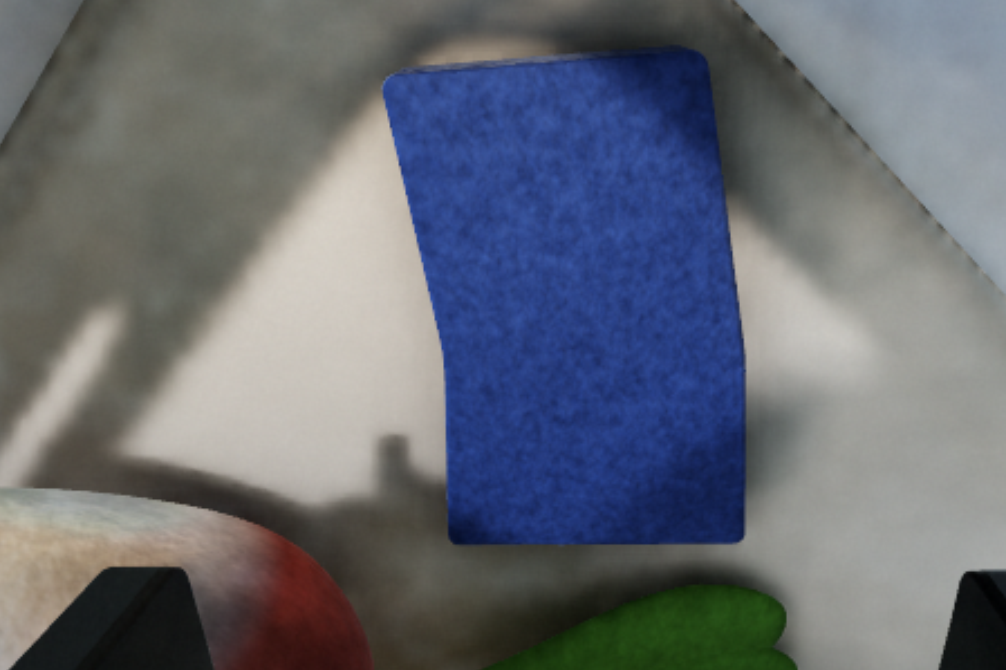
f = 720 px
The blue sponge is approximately 5.3 centimeters in width.
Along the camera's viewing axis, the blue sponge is 11.8 centimeters out.
